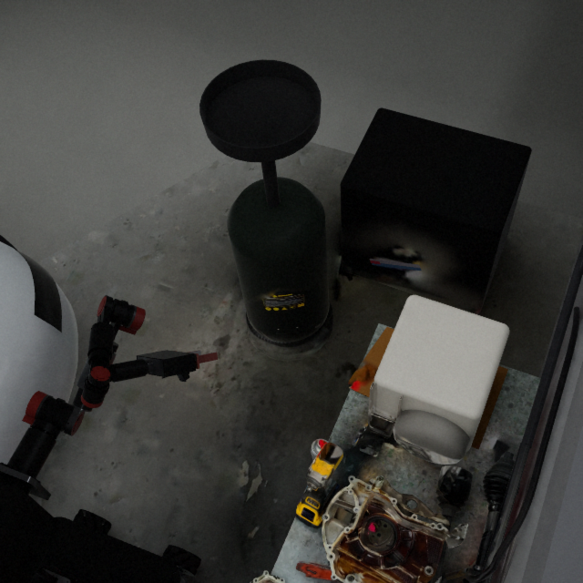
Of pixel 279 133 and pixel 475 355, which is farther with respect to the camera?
pixel 279 133

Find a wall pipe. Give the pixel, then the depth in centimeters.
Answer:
[573,284], 255.1 centimeters

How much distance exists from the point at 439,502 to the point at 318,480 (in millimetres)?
427

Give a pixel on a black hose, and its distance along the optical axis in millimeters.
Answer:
[530, 493], 2044 millimeters

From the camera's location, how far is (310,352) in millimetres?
3623

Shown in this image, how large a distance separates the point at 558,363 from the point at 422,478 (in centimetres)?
66.9

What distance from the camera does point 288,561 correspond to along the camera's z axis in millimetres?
2322

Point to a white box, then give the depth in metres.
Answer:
(429, 366), 2.291 metres

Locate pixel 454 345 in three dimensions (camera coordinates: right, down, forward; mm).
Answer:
(474, 158, 2321)

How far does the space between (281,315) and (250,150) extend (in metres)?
1.02

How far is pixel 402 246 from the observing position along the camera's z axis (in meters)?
3.49

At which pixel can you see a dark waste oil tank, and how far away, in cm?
[275, 255], 295.5 cm

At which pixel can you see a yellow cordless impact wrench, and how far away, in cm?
(317, 476), 220.1 cm

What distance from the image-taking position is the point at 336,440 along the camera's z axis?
2.51 meters

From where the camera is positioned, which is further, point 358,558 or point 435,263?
point 435,263

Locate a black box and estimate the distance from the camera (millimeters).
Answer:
[397, 180], 3305 millimeters

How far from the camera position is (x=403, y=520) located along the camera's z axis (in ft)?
7.33

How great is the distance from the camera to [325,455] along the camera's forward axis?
87.67 inches

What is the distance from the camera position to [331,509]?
2264mm

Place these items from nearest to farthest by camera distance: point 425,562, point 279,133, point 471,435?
point 425,562
point 471,435
point 279,133

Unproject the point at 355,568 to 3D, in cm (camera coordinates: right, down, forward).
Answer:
(17.6, 75.8, 217.6)

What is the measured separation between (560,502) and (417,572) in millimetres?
736

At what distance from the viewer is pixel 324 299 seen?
341.8 centimetres
